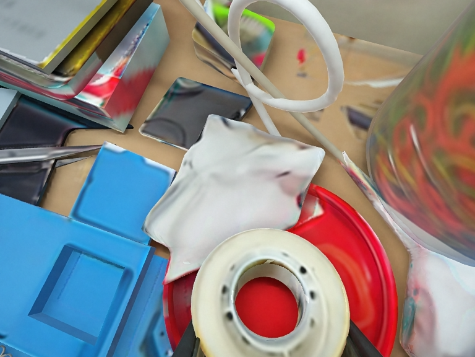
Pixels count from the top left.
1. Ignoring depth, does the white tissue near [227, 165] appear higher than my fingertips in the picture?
yes
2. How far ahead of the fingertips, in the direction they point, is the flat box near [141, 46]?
96 millimetres
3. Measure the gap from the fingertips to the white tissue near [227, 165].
68 millimetres
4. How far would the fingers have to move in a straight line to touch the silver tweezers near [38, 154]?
140 millimetres
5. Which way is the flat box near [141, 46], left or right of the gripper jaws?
left
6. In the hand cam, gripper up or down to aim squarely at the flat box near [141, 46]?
up
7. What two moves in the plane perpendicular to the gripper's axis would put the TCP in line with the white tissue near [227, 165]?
left by 16 millimetres / up by 41 millimetres
